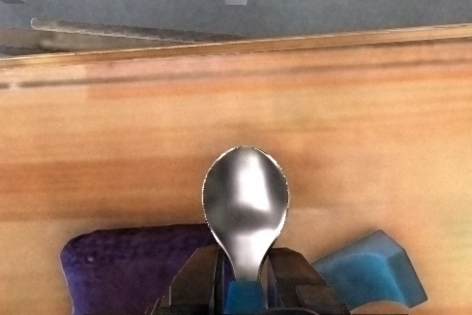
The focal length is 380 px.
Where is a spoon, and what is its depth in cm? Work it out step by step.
Pixel: (248, 182)
Opposite edges: (210, 229), (281, 229)
Size in pixels = 281 - 210 = 71 px
Physical size ≈ 2.6 cm
Distance from the camera = focal length * physical size / size in pixels = 380 * 2.6 / 71 = 13.9 cm
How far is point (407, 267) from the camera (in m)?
0.177
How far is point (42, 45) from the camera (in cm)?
20.2
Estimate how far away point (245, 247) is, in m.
0.144
